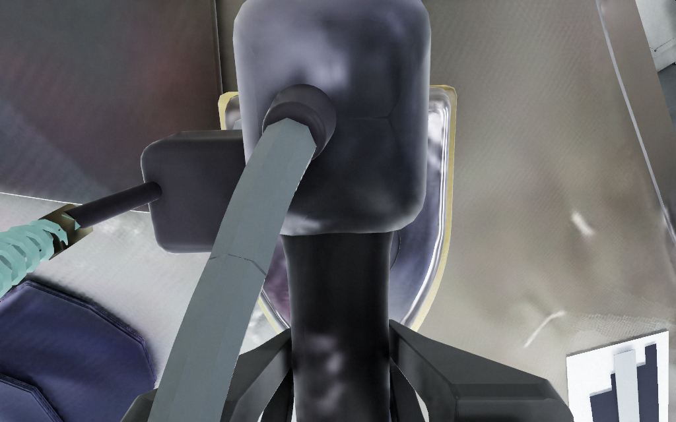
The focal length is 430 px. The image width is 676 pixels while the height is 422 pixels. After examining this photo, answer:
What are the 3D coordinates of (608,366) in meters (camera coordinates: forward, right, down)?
(0.356, 0.223, 0.128)

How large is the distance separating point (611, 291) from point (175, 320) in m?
0.33

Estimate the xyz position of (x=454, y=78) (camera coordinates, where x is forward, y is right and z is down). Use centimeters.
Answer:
(25.5, 6.9, -7.9)

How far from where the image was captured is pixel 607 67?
0.856 ft

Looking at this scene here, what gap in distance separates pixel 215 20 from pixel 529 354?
33.2 cm

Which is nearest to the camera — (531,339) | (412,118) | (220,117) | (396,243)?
(412,118)

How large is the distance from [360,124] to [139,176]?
0.713 ft

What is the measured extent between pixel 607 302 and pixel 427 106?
1.045 feet

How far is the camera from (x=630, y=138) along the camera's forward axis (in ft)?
0.92

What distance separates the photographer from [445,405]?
0.08 meters

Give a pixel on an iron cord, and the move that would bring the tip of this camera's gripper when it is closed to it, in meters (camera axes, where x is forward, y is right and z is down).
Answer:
(267, 184), offset (-0.089, -0.011, -0.049)

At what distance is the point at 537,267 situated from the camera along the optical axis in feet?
1.03

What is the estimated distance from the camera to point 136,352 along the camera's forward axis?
0.32m

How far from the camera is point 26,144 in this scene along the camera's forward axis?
0.25 metres

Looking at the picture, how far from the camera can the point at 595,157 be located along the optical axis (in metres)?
0.28

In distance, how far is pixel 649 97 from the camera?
0.917 feet

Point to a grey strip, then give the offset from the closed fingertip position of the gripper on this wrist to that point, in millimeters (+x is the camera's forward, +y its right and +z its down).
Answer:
(625, 410), offset (223, 248, 128)

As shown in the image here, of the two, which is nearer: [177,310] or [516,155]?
[516,155]

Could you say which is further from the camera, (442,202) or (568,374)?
(568,374)
